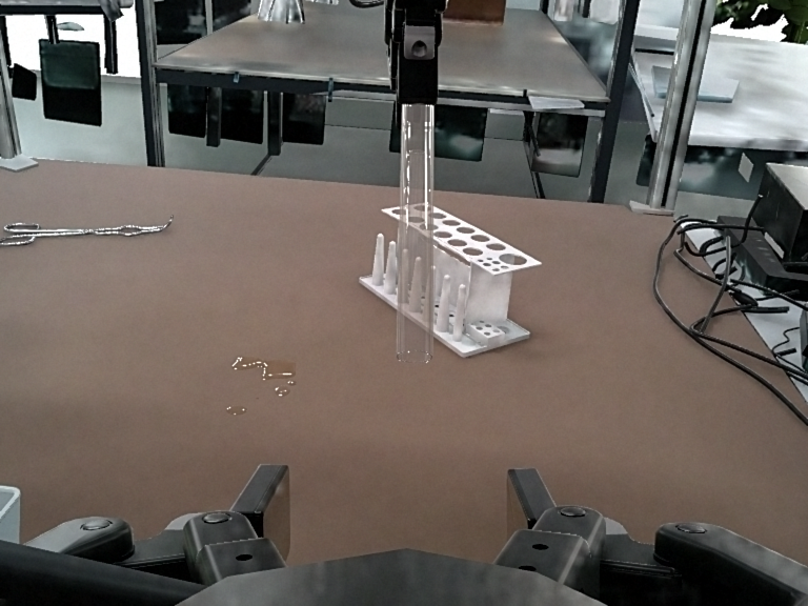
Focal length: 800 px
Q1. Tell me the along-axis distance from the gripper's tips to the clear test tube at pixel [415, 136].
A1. 0.237 m along the approach axis.

